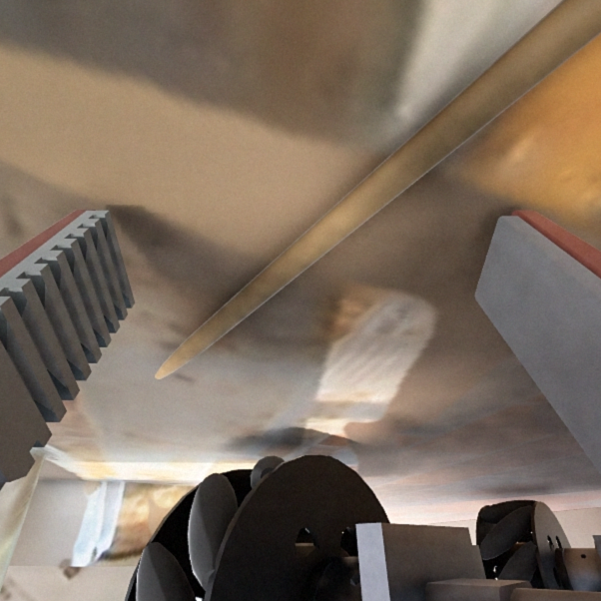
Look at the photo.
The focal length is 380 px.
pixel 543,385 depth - 5.7 cm.
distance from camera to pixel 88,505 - 35.6 cm.
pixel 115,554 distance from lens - 34.4 cm.
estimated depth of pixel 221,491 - 19.0 cm.
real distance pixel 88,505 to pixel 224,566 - 28.4 cm.
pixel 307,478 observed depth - 19.7 cm.
